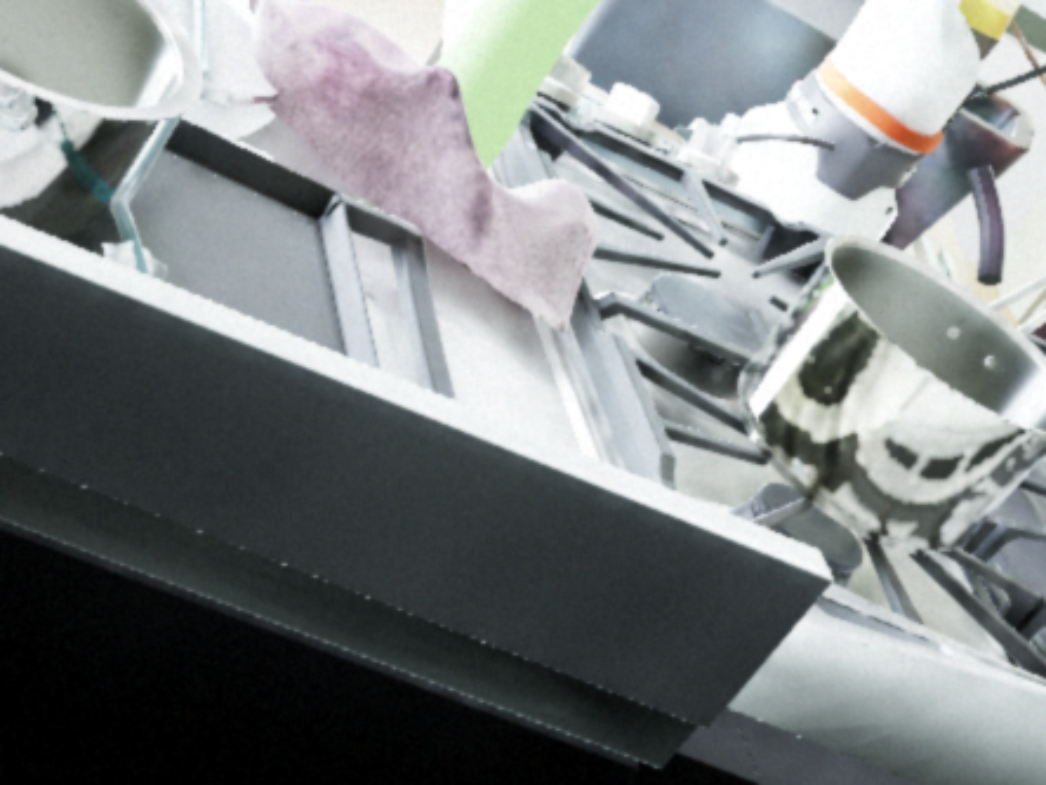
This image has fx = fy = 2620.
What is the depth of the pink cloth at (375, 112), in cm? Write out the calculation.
Physical size ~ 23.9 cm
Opposite edges: (254, 30), (590, 259)
Size in the image = sqrt((590 - 254)**2 + (259 - 30)**2) = 407 px
Depth = focal length * physical size / size in the image = 2620 * 23.9 / 407 = 153.9 cm
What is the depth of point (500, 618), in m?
1.24
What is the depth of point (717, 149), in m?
1.86
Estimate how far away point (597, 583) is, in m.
1.23
